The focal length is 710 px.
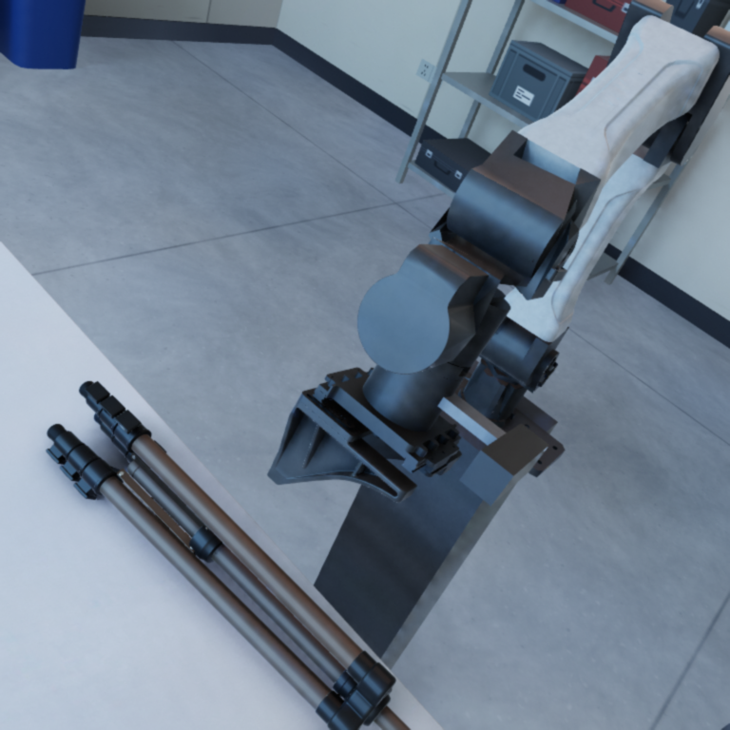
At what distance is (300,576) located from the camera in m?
0.661

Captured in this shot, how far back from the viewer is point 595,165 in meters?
0.443

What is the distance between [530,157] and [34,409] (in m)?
0.535

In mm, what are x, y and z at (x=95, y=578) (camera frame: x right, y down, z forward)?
(-226, 179, 596)

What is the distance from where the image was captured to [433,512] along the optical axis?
846mm

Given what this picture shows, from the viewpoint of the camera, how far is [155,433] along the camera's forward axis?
0.736 m

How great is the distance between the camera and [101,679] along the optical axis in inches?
21.12

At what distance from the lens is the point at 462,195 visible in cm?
44.0

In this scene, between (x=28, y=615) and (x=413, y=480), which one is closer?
(x=28, y=615)

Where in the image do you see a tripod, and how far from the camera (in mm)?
(162, 485), 632 mm

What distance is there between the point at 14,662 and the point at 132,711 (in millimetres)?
94

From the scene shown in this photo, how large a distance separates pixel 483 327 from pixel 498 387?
0.334m

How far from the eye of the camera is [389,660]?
1100mm

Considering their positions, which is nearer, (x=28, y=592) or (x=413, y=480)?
(x=28, y=592)

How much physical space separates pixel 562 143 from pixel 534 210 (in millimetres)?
62

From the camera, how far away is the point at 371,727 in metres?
0.574

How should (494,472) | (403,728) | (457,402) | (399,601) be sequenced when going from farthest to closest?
1. (399,601)
2. (403,728)
3. (457,402)
4. (494,472)

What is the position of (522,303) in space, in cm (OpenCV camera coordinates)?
(15.7, -6.1, 71.0)
